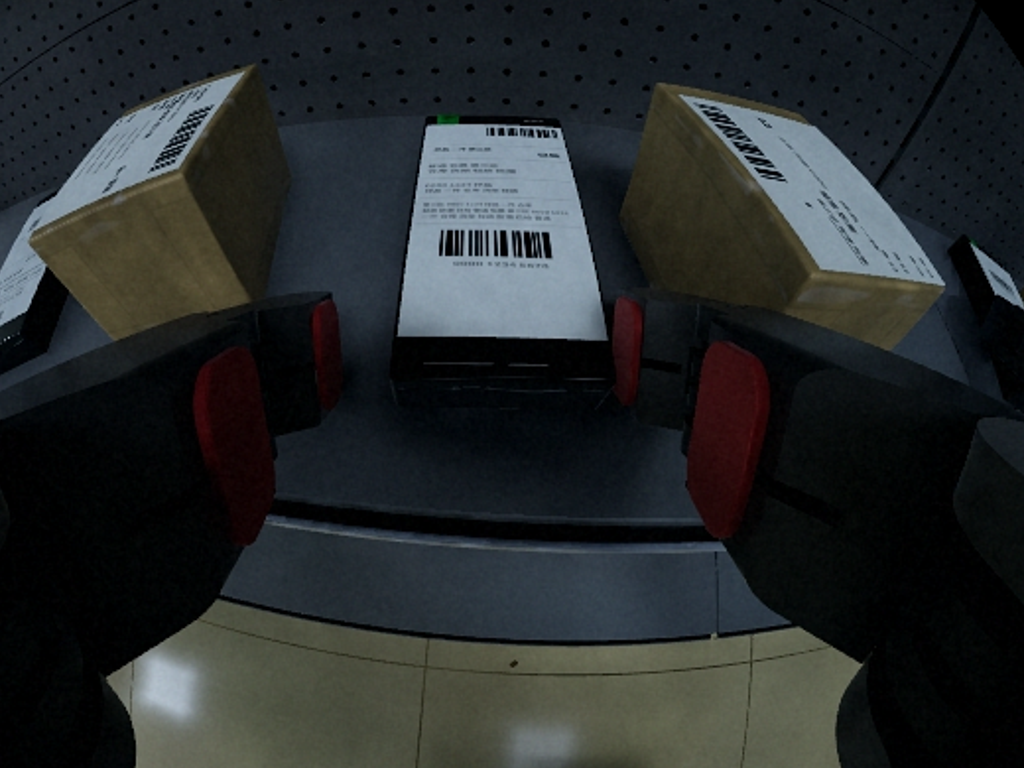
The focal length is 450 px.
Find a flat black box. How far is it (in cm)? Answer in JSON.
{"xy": [534, 272], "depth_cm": 16.7}
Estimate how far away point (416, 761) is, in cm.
60.1
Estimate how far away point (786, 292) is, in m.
0.106
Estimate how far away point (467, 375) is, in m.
0.149
